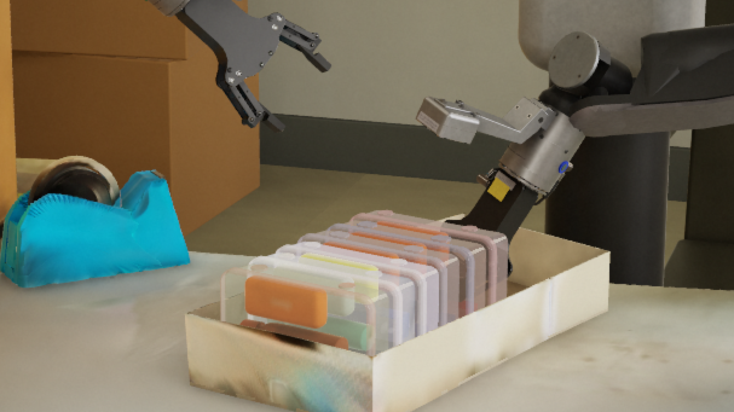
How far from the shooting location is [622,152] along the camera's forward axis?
2526 millimetres

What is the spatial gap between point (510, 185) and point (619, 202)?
0.240 m

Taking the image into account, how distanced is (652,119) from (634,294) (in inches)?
9.06

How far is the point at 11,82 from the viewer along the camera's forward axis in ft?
8.552

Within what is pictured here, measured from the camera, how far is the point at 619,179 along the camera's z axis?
2.533 meters

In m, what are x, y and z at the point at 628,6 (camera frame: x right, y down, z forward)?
(0.264, -0.202, 2.461)

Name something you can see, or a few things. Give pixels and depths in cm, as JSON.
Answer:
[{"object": "blue tape dispenser", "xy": [56, 227], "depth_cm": 247.3}, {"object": "translucent plastic tub", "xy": [437, 260], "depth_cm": 220.2}, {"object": "packed clear tub", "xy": [477, 256], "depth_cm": 224.3}, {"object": "cream tray", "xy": [435, 360], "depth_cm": 216.5}]

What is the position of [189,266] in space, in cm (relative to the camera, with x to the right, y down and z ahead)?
(-18.5, 6.3, 254.1)

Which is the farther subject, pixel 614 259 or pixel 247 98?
pixel 614 259

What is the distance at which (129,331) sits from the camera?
234.4 centimetres

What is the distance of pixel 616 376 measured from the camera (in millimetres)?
2233

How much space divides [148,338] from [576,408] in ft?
1.420

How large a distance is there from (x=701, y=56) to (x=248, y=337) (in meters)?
0.516

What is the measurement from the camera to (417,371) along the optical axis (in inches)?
84.36

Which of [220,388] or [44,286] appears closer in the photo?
[220,388]

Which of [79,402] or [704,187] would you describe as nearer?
[79,402]

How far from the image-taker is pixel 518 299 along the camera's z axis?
2269 mm

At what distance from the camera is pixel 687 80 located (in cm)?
229.5
